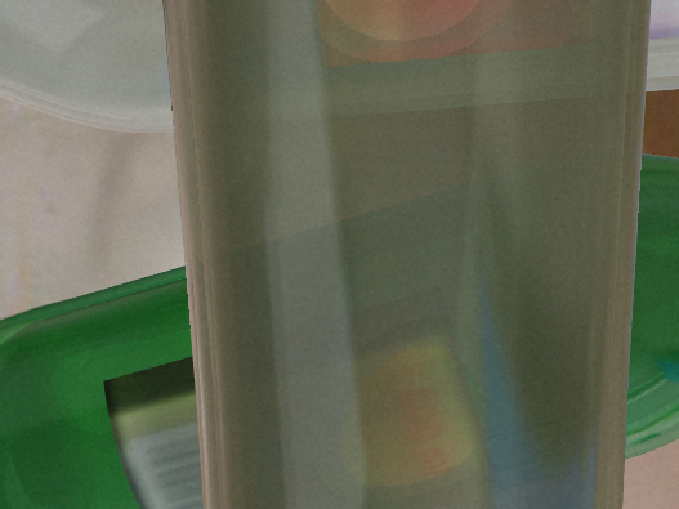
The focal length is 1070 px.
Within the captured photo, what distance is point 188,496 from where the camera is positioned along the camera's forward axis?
0.740 feet

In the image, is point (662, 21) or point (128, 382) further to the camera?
point (128, 382)

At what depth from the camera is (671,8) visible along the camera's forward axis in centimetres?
18.9

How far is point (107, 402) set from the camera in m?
0.226

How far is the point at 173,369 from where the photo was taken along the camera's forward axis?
0.739ft

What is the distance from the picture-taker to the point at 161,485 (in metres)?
0.225

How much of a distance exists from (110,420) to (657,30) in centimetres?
13.4

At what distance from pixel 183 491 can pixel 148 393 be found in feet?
0.071

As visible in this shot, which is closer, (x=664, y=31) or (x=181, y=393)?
(x=664, y=31)

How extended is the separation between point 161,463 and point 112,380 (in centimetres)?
2.0

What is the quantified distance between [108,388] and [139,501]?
0.081ft

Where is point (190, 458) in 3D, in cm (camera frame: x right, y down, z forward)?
(-3.1, 4.2, 22.3)

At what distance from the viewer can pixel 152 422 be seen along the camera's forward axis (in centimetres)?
22.4

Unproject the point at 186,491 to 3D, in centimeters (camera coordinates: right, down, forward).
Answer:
(-3.2, 4.9, 22.5)

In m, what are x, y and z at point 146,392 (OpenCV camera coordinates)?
(-0.040, 0.029, 0.225)

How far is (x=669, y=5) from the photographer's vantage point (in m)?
0.189

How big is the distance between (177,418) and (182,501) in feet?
0.060

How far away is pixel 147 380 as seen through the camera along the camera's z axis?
0.226 m

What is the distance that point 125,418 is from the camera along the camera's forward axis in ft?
0.738

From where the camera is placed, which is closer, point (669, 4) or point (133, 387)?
point (669, 4)
